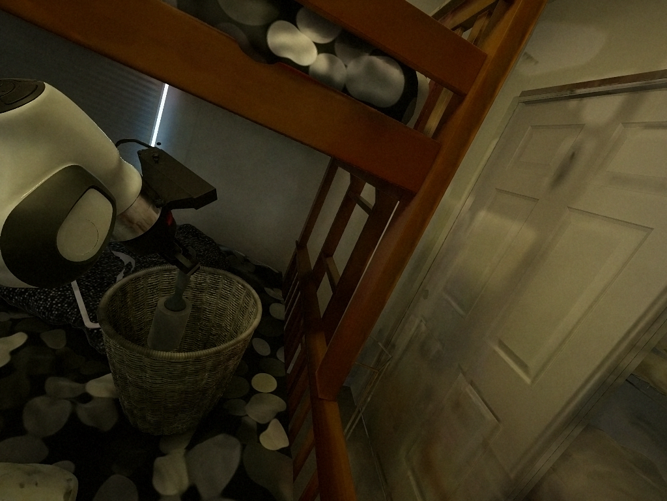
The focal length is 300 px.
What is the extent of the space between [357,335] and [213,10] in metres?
0.592

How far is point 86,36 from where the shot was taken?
39.6 cm

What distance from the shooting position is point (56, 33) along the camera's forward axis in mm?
391

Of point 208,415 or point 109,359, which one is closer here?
point 109,359

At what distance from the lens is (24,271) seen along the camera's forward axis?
0.777 ft

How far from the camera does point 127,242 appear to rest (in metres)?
0.392

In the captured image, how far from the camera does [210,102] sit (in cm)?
44.6

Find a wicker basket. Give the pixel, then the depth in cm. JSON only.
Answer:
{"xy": [179, 392], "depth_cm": 51.3}

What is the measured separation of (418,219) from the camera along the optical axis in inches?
21.47

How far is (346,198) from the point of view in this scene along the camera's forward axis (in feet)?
4.048

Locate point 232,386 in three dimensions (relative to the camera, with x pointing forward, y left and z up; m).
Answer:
(0.734, 0.249, -0.337)

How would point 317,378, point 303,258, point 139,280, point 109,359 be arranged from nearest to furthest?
point 109,359 < point 139,280 < point 317,378 < point 303,258

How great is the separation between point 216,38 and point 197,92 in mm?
77

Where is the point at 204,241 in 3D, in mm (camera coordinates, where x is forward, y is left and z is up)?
(1163, 505, 34)

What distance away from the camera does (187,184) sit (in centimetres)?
41.4

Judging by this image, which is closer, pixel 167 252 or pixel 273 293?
pixel 167 252

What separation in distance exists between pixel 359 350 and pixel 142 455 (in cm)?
44.4

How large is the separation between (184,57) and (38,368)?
670 millimetres
